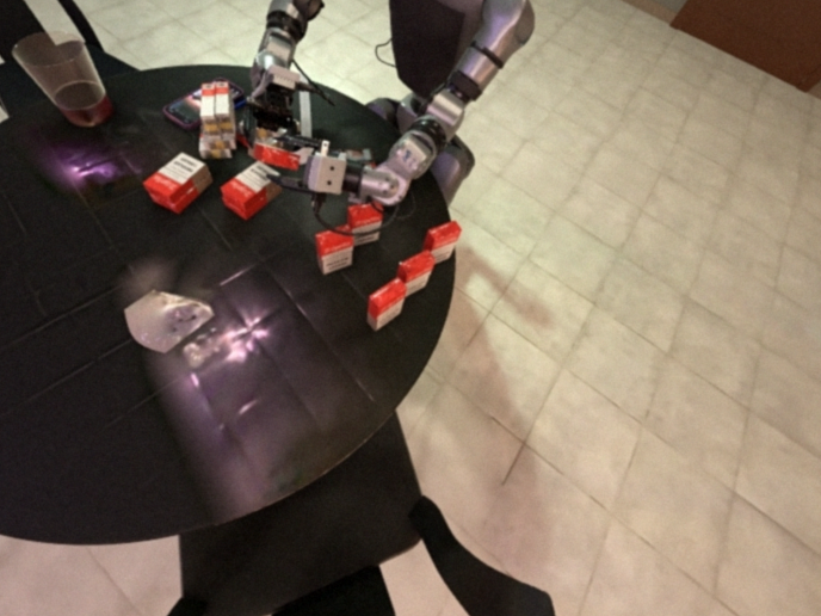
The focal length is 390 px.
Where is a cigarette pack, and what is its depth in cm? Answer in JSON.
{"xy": [419, 276], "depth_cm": 64.0}
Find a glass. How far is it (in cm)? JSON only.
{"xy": [48, 53], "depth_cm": 72.4}
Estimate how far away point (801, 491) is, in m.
1.339
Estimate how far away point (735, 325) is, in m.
1.643
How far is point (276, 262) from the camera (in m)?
0.683
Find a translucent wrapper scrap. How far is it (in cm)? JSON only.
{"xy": [166, 314], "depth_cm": 59.9}
